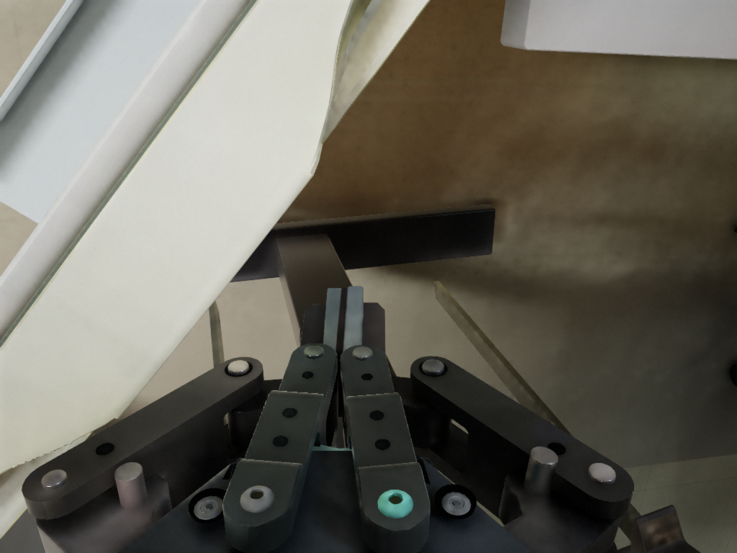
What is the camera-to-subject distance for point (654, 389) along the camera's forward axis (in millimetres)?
1397

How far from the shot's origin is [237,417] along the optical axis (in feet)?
0.53

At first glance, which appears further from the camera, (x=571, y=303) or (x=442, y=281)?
(x=571, y=303)

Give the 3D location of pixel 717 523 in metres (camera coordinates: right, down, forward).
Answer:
(0.887, 0.627, 1.634)

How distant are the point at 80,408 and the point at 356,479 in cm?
10.6

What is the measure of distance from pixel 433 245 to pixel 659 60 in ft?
1.68

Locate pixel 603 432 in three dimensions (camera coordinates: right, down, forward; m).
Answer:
(0.518, 0.343, 1.415)

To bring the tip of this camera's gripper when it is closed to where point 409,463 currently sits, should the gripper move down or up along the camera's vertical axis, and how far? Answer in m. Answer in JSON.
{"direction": "down", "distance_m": 0.024}

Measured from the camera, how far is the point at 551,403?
1.35m

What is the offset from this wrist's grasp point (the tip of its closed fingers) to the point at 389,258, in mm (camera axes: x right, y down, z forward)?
(41, -40, 795)

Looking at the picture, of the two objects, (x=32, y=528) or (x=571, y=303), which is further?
(x=571, y=303)

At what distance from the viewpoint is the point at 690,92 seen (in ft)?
3.71

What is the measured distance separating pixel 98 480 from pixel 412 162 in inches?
38.23

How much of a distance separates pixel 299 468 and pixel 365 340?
0.225 feet

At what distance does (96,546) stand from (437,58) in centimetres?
97.9

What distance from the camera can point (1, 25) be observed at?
0.86 m

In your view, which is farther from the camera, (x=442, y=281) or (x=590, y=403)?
(x=590, y=403)

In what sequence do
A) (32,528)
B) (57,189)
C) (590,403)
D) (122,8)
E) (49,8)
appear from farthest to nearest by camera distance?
(590,403) → (32,528) → (49,8) → (57,189) → (122,8)

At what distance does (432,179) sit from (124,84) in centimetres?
63.2

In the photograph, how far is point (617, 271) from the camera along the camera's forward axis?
1.25 m

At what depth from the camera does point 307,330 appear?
19.1cm

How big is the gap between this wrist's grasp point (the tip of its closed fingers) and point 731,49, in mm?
269

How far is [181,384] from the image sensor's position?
3.719 feet

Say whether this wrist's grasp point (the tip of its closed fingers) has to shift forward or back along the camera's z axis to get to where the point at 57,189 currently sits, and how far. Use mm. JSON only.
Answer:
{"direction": "forward", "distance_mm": 345}

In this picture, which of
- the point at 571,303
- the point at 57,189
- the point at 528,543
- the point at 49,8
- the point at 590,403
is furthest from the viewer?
the point at 590,403

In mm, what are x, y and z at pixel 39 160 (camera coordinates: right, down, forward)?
(-279, -98, 546)

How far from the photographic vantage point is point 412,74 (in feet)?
3.31
